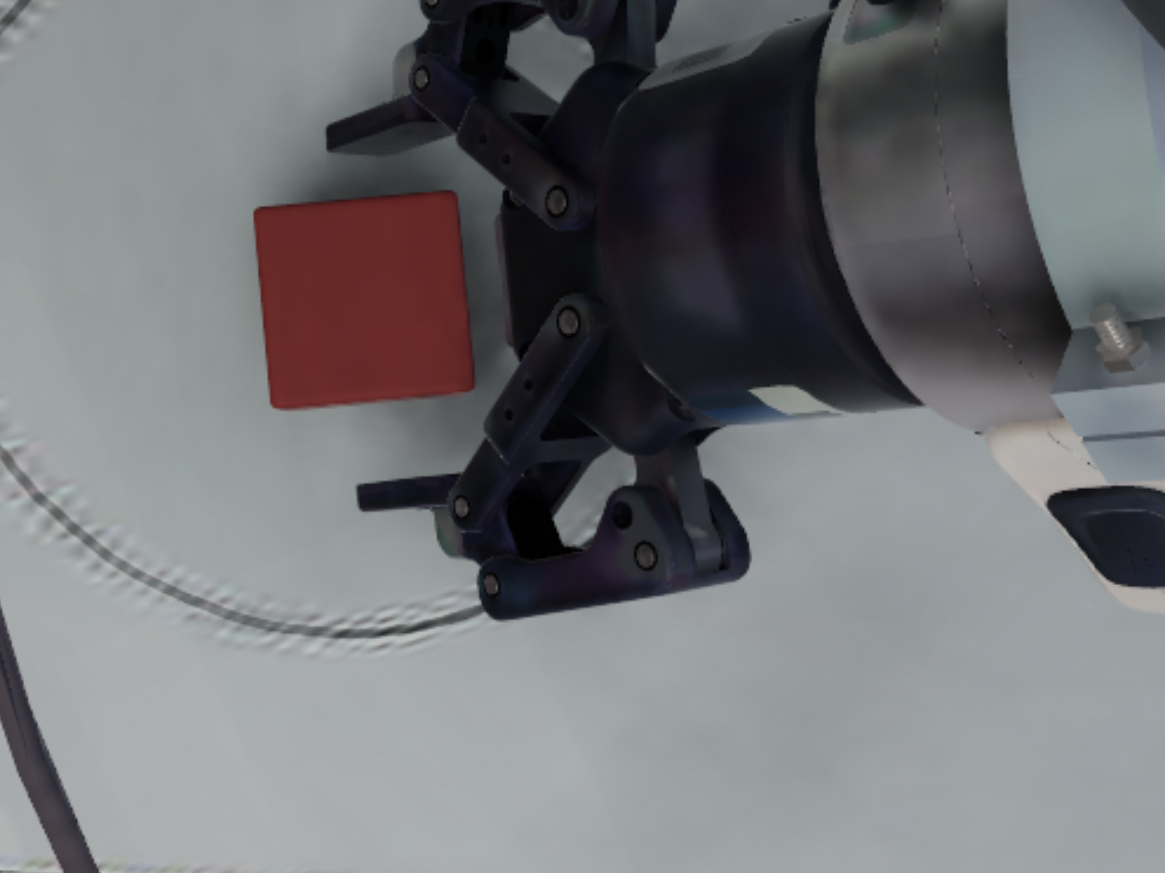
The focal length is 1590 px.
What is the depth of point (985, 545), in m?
0.442
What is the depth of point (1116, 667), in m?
0.442
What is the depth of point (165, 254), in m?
0.437
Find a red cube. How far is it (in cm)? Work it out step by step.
Pixel: (327, 273)
Edge pixels: (261, 310), (467, 291)
Size in pixels = √((467 − 261)² + (310 − 291)²) = 207 px
True size ≈ 5.0 cm
Distance from the camera = focal length × true size ÷ size in pixels = 1590 × 5.0 ÷ 207 = 38.4 cm
